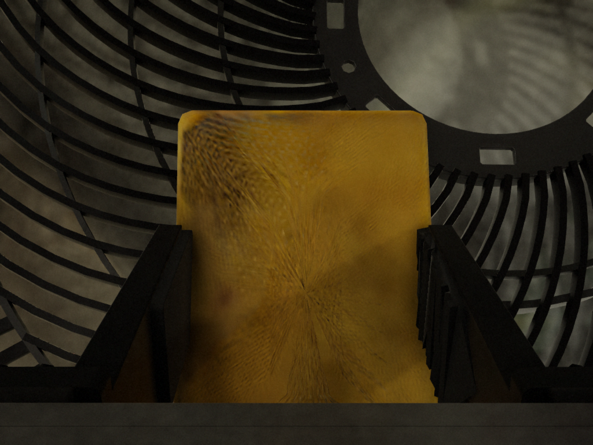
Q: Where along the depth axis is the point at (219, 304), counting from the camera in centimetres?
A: The point at (219, 304) has a depth from the camera of 19.0 cm.
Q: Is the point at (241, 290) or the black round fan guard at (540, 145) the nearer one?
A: Between the black round fan guard at (540, 145) and the point at (241, 290), the nearer to the camera turns out to be the point at (241, 290).
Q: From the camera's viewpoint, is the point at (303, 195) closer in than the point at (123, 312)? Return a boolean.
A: False
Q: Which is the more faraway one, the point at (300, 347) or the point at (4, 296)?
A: In this photo, of the point at (300, 347) and the point at (4, 296), the more distant one is the point at (4, 296).
